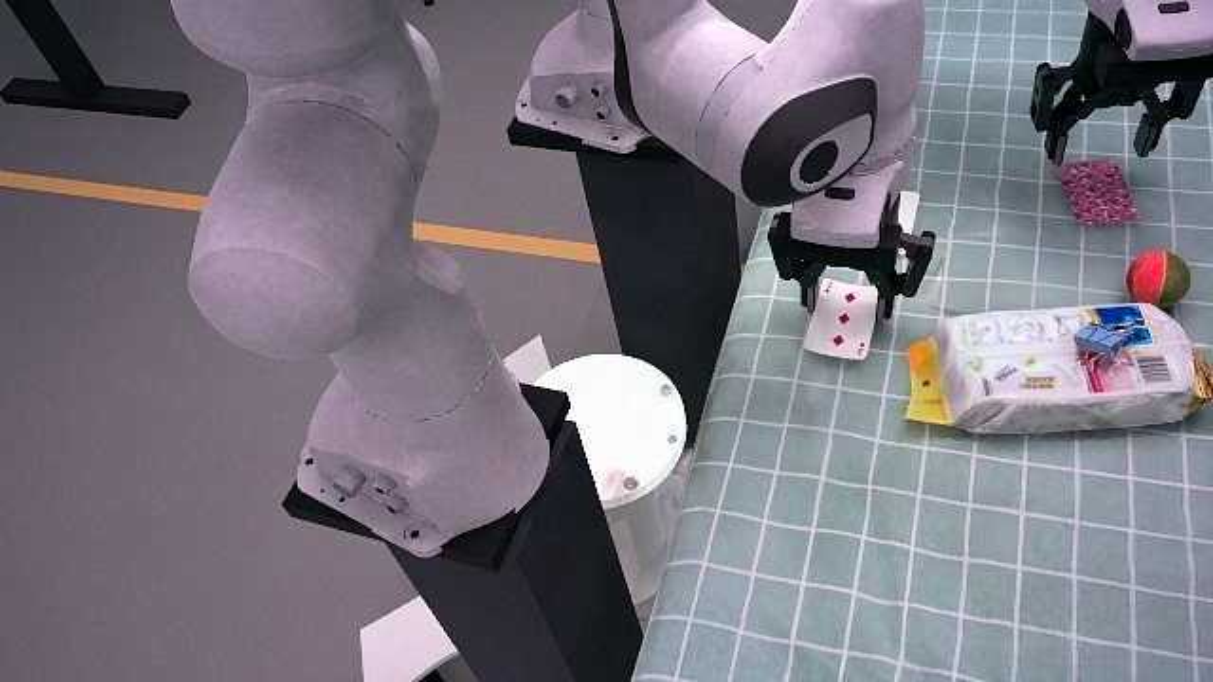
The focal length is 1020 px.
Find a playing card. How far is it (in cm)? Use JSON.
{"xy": [840, 326], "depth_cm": 91.0}
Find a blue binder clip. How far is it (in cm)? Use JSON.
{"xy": [1104, 345], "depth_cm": 78.4}
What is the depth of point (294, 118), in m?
0.572
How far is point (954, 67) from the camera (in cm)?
113.0
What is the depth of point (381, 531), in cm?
83.8
